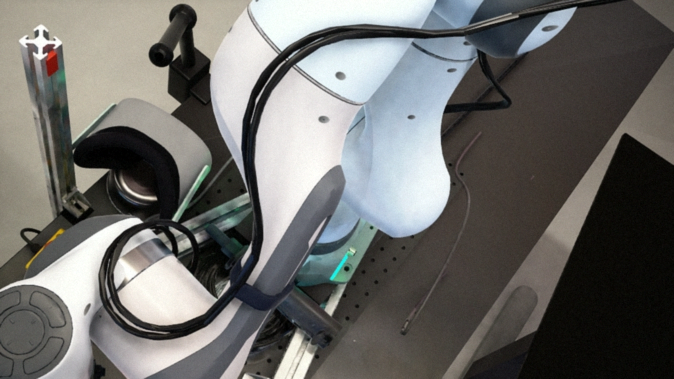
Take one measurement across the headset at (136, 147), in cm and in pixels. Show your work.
True size: about 17.9 cm
Opposite edges: (93, 120), (198, 188)
Size in the image = sqrt((198 - 93)^2 + (188 - 120)^2) = 125 px
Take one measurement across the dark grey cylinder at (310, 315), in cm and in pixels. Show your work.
True size: about 4.3 cm
Opposite edges: (299, 328), (319, 306)
Size in the image = sqrt((319 - 299)^2 + (328 - 306)^2) = 30 px
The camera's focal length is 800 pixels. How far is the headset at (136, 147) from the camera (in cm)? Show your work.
Depth = focal length * true size / size in the image = 800 * 17.9 / 125 = 114.6 cm
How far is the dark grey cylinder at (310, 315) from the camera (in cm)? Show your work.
Depth = focal length * true size / size in the image = 800 * 4.3 / 30 = 114.7 cm
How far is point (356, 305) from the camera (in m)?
1.236
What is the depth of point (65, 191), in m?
1.149
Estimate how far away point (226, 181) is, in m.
1.262
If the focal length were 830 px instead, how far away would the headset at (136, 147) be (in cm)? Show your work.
Depth = focal length * true size / size in the image = 830 * 17.9 / 125 = 118.9 cm
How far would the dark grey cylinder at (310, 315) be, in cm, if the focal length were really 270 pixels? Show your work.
Depth = focal length * true size / size in the image = 270 * 4.3 / 30 = 38.7 cm
